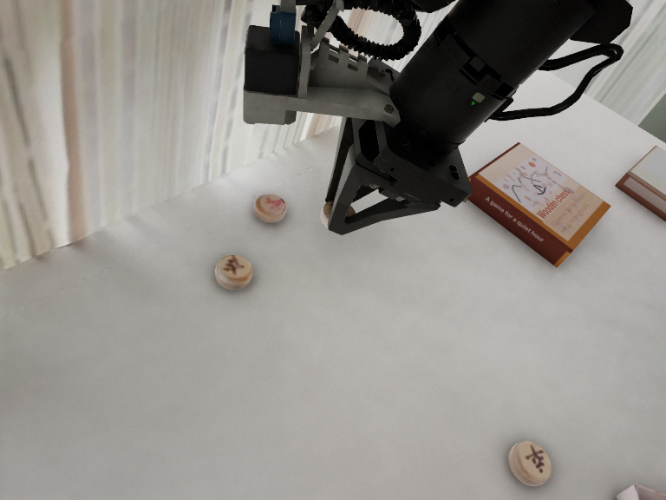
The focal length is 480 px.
Comparing the flat rectangular box at <509, 191> with the point at <312, 69>, the nearer to the camera is the point at <312, 69>.
Comparing the point at <663, 115> with the point at <578, 94>, the nearer to the camera is the point at <578, 94>.
Comparing the point at <230, 256> with the point at <398, 162>, the nearer to the camera is the point at <398, 162>.
Relative to the camera, the point at <447, 187> sits at a depth of 11.0 inches.
The segment joining the point at <398, 162> and the point at <663, 115> has a length of 60.1 inches.
